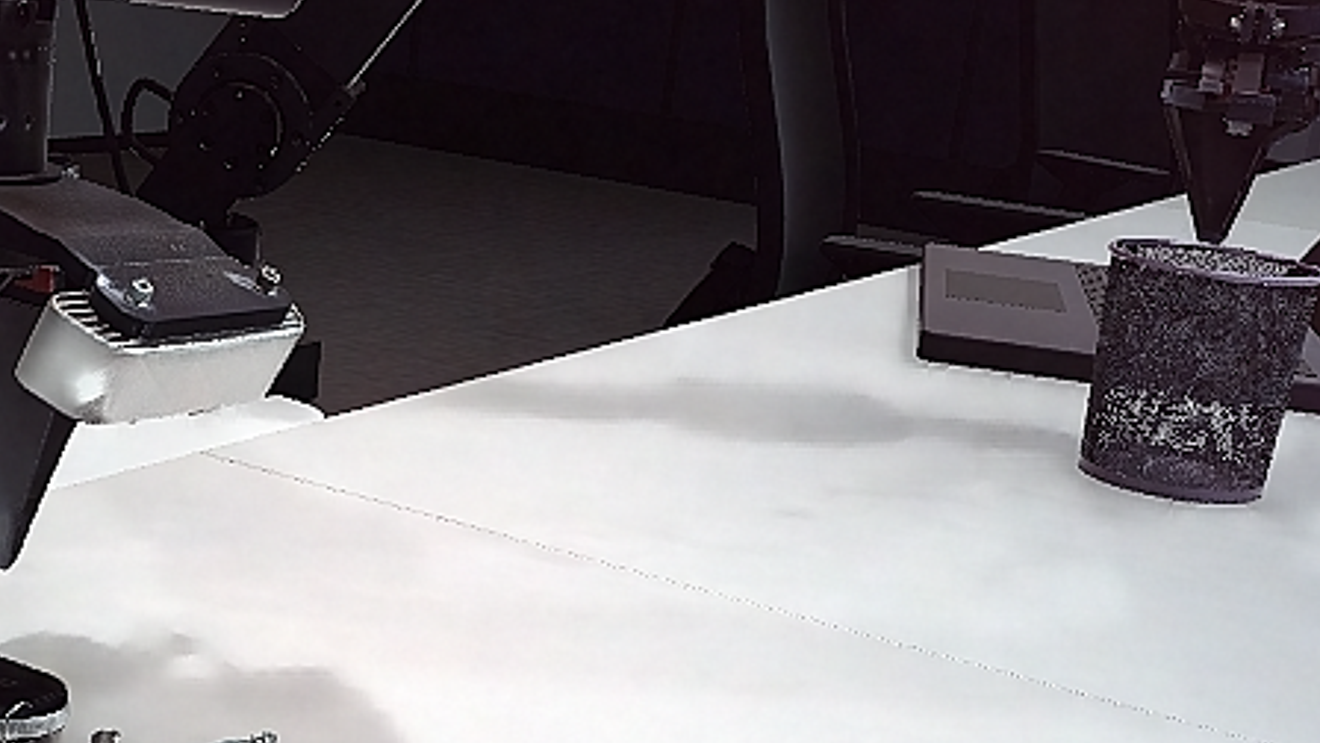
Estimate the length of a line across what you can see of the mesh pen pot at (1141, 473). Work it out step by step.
True size: about 8.3 cm
Edge pixels: (1096, 358), (1290, 386)
Size in the image = sqrt((1290 - 1096)^2 + (386 - 358)^2) = 196 px
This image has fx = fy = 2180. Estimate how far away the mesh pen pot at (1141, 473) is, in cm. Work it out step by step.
Distance = focal length * true size / size in the image = 2180 * 8.3 / 196 = 92.3 cm
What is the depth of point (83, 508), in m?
0.781
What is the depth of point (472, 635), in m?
0.691
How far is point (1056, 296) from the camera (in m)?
1.337
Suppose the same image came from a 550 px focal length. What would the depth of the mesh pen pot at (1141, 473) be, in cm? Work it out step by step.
Distance = focal length * true size / size in the image = 550 * 8.3 / 196 = 23.3 cm
